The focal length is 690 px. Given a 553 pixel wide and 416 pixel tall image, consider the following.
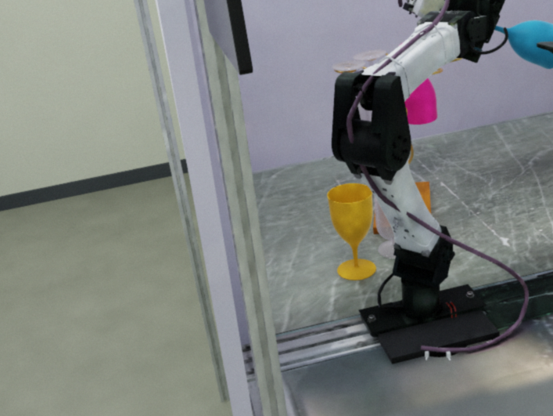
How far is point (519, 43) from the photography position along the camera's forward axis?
1288mm

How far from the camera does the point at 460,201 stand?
153.1 centimetres

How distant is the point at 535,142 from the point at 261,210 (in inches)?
28.80

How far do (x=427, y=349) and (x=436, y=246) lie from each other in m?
0.161

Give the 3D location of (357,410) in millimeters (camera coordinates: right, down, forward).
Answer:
(117, 292, 1001)

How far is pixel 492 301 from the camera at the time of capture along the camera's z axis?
3.914 feet

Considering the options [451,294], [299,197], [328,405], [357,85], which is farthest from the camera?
[299,197]

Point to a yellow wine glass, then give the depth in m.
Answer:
(357, 220), 1.247 m

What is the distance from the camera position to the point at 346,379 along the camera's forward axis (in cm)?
106.2

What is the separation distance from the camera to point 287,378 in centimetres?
108.3

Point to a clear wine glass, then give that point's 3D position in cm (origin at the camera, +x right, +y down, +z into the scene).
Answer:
(375, 55), at (21.1, -32.4, 147.0)

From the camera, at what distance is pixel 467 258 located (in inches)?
52.18

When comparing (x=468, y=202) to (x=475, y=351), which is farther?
(x=468, y=202)

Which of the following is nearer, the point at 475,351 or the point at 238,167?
the point at 238,167

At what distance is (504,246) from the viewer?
1345 mm

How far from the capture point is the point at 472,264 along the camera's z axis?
4.278 ft

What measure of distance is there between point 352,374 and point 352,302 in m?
0.198

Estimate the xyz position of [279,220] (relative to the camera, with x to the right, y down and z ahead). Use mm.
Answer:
(7, 28, 1564)

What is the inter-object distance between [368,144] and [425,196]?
2.132 feet
